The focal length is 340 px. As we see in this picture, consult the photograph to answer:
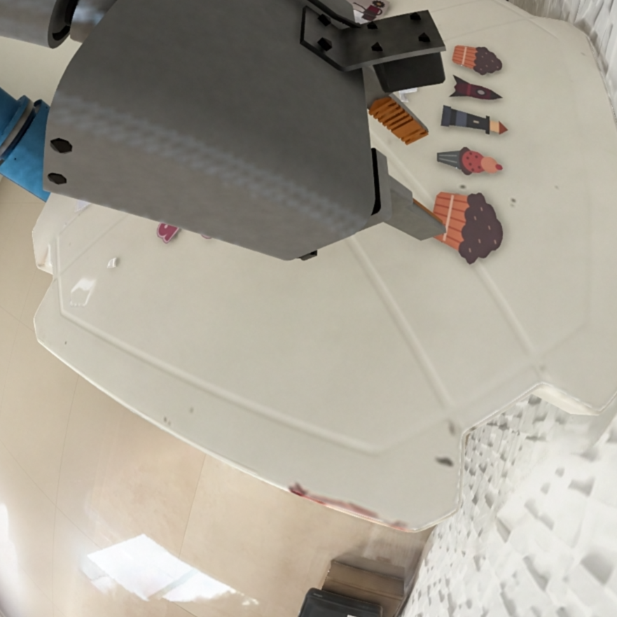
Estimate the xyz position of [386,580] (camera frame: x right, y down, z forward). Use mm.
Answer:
(187, 645, 616)

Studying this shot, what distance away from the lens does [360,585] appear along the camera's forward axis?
58.9 centimetres

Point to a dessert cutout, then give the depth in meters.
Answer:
(457, 159), 0.208 meters

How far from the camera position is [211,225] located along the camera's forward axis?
91mm

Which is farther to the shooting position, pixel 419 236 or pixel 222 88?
pixel 419 236

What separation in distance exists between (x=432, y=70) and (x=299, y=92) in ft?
0.169

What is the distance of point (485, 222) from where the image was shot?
7.58 inches

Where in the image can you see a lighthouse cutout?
[465, 122]

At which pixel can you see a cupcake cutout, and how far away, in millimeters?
(465,225), 196 millimeters

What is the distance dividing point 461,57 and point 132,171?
1.033 ft

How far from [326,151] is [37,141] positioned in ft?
2.087

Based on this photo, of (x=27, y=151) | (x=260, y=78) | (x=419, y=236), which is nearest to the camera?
(x=260, y=78)

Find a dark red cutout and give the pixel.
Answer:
[480,92]

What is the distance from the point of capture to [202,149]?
0.061 metres

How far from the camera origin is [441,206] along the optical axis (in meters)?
0.203

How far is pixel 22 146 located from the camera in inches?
15.52

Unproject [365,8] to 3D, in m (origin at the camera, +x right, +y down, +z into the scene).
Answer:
(0.066, -0.334, 0.273)

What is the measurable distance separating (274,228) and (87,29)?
0.088 metres

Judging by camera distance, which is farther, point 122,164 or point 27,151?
point 27,151

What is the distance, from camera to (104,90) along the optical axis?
0.045m

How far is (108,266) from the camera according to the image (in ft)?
0.889
